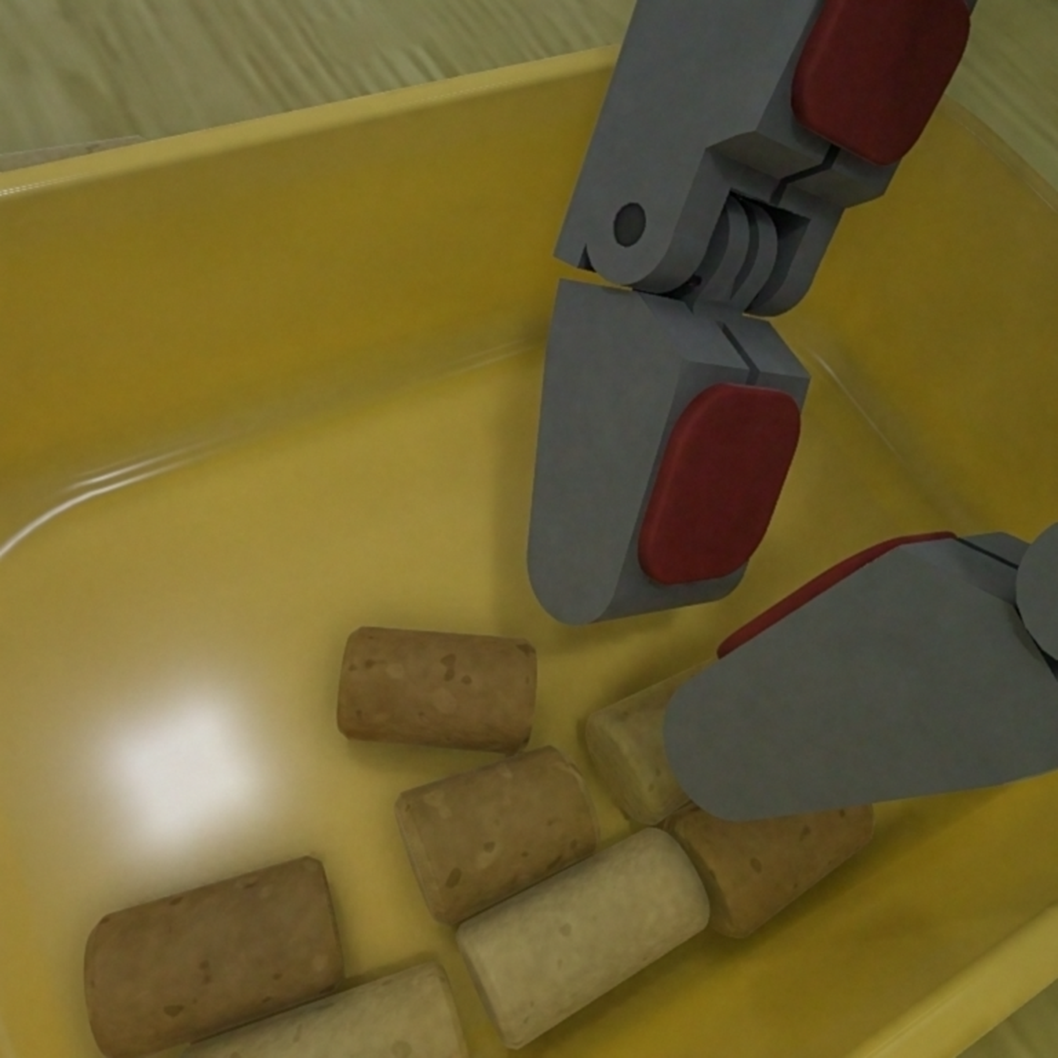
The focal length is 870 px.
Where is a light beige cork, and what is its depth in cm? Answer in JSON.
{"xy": [587, 945], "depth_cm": 13.4}
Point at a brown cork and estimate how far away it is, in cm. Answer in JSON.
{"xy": [444, 708], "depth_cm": 14.9}
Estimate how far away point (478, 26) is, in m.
0.279
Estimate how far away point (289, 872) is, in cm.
13.5
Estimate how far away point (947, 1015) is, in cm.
9.5
